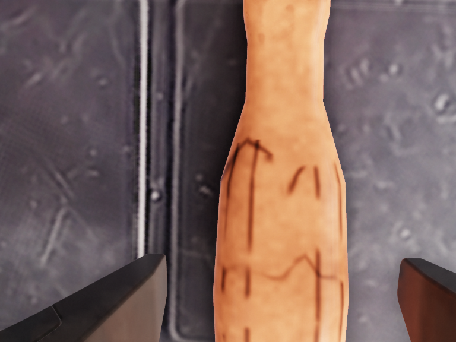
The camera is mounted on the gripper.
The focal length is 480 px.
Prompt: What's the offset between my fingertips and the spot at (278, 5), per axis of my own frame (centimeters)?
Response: left 0 cm, up 6 cm, forward 1 cm

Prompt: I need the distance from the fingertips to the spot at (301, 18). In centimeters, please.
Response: 6 cm

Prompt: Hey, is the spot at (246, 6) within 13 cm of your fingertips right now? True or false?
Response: true

